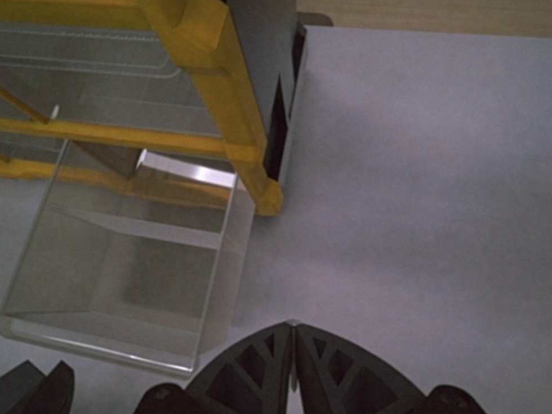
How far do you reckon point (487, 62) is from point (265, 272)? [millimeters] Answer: ~277 millimeters
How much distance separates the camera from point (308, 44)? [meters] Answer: That's 0.343 meters.
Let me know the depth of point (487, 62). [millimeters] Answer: The depth is 315 millimeters.
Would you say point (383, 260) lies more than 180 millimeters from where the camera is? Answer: yes
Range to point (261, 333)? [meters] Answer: Approximately 0.111 meters.
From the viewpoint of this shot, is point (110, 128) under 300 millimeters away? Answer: yes
